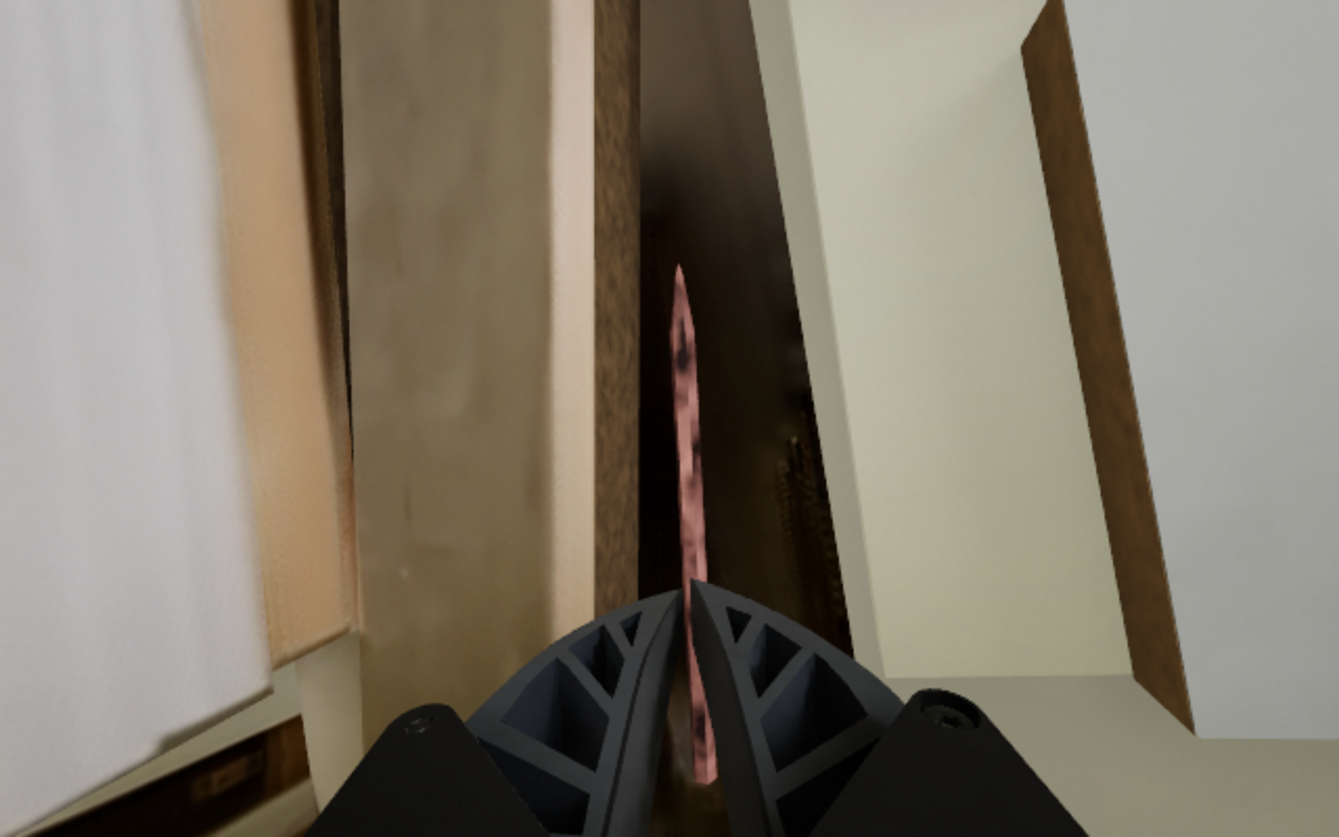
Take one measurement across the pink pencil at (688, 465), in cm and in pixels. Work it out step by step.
True size: about 15.0 cm
Edges: (678, 263), (705, 784)
Size in pixels = sqrt((705 - 678)^2 + (784 - 263)^2) = 522 px
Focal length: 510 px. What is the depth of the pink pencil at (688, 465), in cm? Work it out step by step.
Depth = focal length * true size / size in pixels = 510 * 15.0 / 522 = 14.7 cm
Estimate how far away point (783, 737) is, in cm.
7.1
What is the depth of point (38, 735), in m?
0.073
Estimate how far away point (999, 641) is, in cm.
10.2
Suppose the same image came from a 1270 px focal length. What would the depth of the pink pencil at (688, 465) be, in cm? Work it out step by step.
Depth = focal length * true size / size in pixels = 1270 * 15.0 / 522 = 36.5 cm
